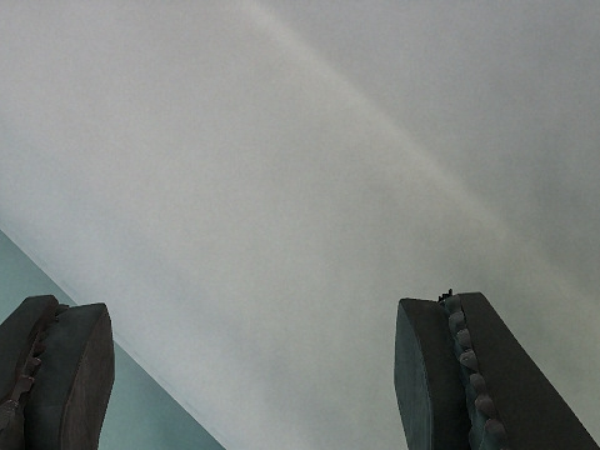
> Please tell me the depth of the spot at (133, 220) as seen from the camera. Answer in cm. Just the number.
36.6
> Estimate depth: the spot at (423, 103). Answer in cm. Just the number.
30.6
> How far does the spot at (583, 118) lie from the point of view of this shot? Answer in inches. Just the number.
11.4
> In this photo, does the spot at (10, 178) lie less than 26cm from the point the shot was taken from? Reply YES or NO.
NO
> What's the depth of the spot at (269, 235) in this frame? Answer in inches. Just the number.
13.6
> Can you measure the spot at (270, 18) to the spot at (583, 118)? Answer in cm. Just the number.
10.7
